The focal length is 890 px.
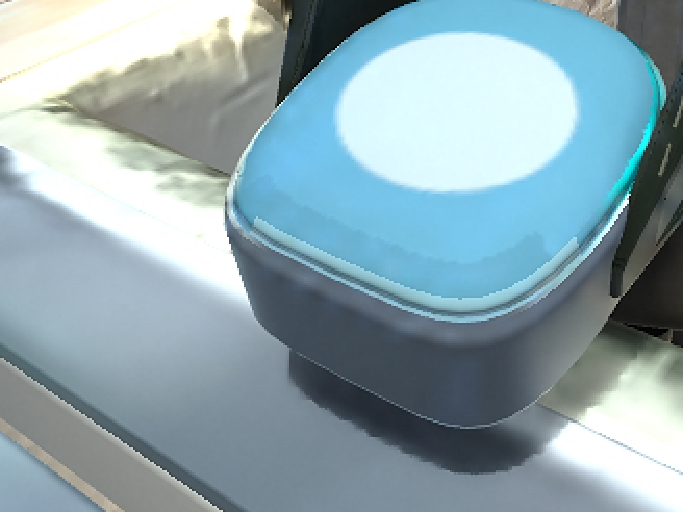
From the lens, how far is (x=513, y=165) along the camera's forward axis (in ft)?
0.48

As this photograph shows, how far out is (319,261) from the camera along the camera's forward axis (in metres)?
0.14

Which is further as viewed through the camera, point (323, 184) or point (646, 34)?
point (646, 34)

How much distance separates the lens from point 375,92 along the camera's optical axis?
16.4 centimetres

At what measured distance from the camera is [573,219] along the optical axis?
5.54 inches

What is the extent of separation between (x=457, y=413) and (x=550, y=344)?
0.02 m

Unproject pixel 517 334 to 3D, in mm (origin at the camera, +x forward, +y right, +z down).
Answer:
(137, 27, 12)

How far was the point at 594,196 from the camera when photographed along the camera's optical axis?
143mm

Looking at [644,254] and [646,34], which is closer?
[644,254]

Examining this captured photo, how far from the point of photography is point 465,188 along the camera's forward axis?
14.6cm

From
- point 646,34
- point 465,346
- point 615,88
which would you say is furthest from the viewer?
point 646,34

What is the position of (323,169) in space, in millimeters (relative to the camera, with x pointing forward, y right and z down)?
(153, -3, -15)

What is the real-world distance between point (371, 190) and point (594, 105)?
0.142 feet

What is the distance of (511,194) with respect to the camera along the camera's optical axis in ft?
0.47

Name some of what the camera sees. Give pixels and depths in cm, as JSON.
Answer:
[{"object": "small rounded container", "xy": [392, 263], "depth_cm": 14.0}]

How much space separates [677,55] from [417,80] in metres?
0.34

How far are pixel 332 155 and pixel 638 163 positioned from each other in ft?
0.17

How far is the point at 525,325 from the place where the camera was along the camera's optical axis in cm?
13.7
